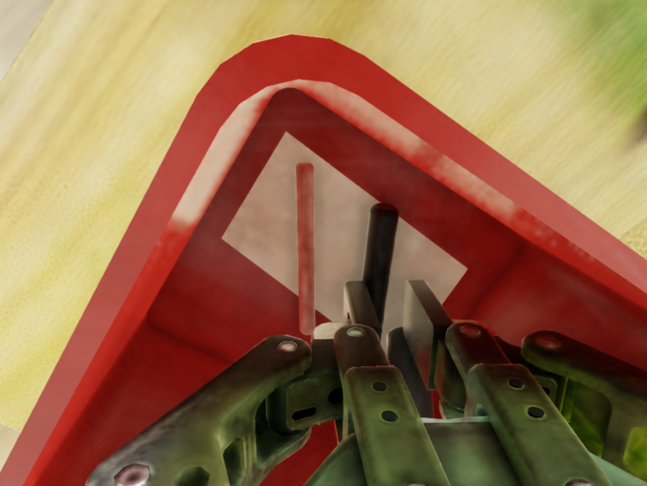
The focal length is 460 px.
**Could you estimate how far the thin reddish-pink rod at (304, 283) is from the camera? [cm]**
16.3

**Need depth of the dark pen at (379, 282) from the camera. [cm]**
16.1

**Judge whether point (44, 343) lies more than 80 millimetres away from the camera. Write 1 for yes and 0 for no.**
1

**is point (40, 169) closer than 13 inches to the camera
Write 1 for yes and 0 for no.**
1

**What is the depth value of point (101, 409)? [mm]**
136

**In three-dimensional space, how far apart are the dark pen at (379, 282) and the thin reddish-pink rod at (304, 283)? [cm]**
2.6

